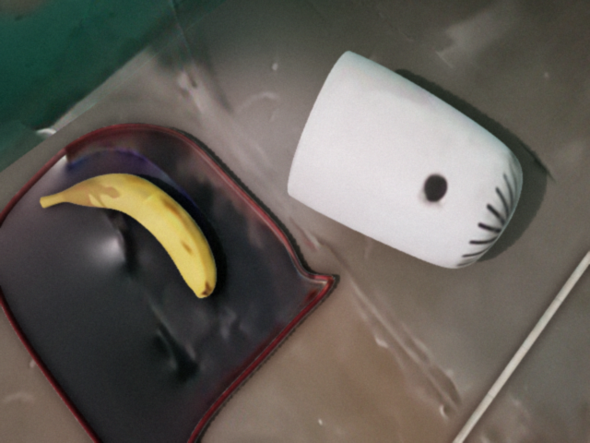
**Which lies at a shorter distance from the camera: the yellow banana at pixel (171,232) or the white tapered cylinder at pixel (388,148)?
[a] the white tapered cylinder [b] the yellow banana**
[a]

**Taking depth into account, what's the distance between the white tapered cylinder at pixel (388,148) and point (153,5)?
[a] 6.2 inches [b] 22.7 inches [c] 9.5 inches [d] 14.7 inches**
[c]

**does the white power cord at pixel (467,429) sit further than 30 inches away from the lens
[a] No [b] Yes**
[a]

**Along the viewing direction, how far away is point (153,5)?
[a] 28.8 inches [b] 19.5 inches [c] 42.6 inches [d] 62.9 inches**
[b]

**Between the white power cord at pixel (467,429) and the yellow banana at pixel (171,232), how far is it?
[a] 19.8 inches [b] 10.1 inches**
[b]

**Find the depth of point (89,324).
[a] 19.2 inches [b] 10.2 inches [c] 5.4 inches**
[a]

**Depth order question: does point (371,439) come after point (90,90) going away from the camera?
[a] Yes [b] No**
[b]

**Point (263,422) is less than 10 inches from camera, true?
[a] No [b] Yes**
[a]

